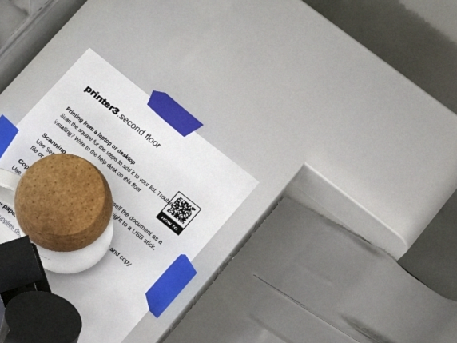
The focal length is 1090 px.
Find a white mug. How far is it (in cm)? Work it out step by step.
Position in the image: (65, 215)
Edge pixels: (20, 232), (99, 170)
Span in the image = sqrt((99 - 20)^2 + (232 - 170)^2) = 100 px
True span: about 8.9 cm
Depth = focal length * true span / span in the image = 1090 * 8.9 / 100 = 97.0 cm
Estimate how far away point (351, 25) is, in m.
1.46
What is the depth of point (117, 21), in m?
1.10
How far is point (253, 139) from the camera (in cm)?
106.6
